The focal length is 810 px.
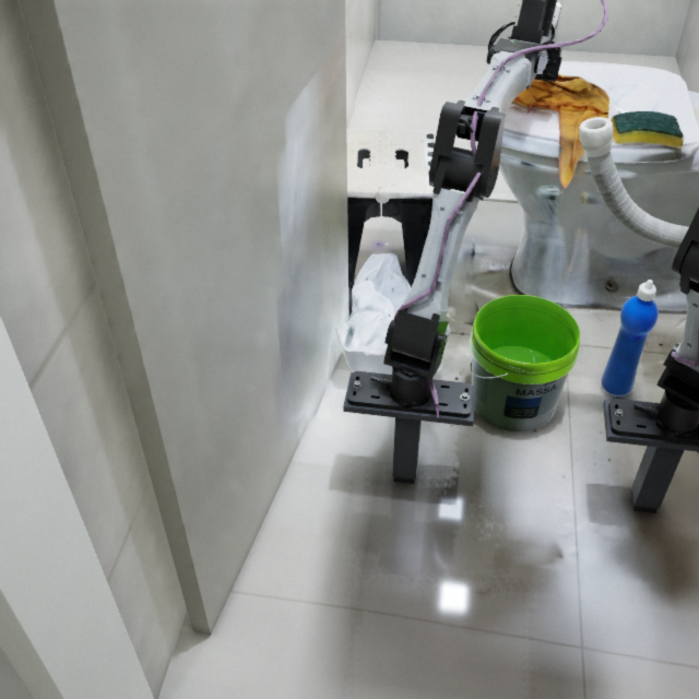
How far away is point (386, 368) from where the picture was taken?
1.552 meters

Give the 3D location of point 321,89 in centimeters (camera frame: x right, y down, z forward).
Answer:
(-4.3, -40.0, 124.5)

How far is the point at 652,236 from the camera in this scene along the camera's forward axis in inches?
50.49

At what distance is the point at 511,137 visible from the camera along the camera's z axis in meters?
1.506

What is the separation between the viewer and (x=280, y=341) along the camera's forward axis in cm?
129.2

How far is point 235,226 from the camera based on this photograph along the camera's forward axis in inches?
40.34

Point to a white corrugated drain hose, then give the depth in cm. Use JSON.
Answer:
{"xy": [591, 134], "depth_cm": 118.4}

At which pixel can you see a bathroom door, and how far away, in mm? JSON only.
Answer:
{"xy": [233, 308], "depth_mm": 1072}

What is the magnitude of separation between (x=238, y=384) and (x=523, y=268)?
2.937 ft

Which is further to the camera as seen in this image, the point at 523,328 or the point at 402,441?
the point at 523,328

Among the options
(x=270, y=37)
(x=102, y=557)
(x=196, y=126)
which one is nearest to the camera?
(x=196, y=126)

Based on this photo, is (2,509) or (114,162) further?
(114,162)

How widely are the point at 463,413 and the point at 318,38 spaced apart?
0.609 metres

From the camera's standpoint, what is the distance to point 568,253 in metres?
1.738

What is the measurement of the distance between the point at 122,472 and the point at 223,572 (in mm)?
357

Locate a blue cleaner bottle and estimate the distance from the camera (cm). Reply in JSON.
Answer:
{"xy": [637, 332], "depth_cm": 147.0}

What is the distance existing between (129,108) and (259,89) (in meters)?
0.310

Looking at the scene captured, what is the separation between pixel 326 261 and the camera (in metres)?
1.458

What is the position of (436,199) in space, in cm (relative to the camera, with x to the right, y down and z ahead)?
(13.0, -22.6, 121.8)

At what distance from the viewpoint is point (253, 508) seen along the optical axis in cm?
133.2
